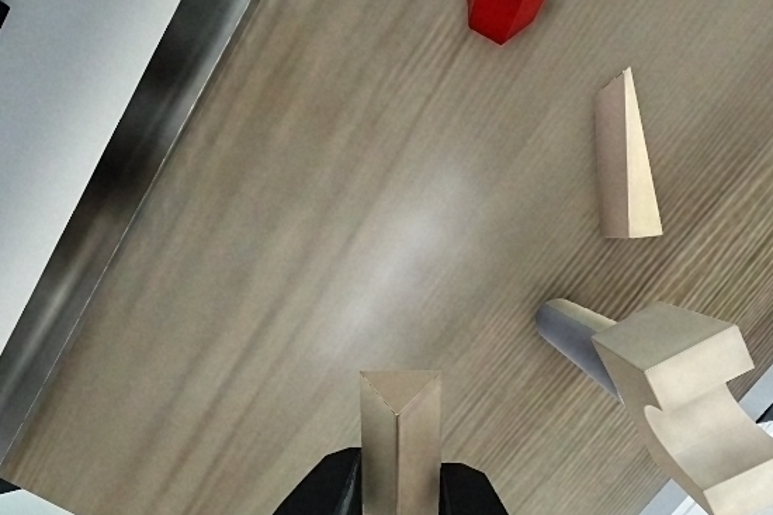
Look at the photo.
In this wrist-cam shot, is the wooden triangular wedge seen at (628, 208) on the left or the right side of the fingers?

right

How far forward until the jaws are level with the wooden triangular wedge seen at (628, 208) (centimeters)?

9 centimetres

